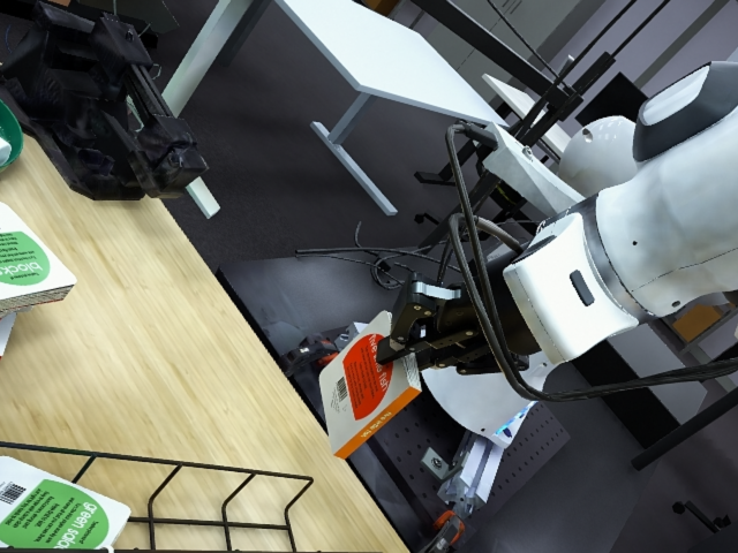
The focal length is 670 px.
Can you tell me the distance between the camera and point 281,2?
2.116 m

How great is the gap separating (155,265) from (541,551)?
1.996 ft

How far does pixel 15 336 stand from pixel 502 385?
51.9 cm

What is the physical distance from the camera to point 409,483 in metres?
0.774

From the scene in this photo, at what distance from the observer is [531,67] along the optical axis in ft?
3.306

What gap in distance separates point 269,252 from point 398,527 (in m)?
1.762

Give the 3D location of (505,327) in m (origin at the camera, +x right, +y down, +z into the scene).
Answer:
(0.092, 0.035, 0.451)

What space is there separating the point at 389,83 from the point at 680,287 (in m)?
1.976

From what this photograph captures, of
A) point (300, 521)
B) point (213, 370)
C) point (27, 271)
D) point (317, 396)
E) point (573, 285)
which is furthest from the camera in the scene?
point (317, 396)

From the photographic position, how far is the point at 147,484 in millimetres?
545

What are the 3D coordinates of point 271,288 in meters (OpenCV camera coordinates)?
(-0.129, 0.016, 0.889)

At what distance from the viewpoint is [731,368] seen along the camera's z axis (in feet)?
1.421

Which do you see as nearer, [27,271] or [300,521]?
[27,271]

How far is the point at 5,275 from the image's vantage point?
1.666ft

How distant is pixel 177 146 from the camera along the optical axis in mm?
711

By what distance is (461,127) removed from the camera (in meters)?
0.442

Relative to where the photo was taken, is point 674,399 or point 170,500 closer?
point 170,500

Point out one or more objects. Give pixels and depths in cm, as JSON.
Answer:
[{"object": "black wire rack", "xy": [296, 497], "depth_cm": 60.5}]
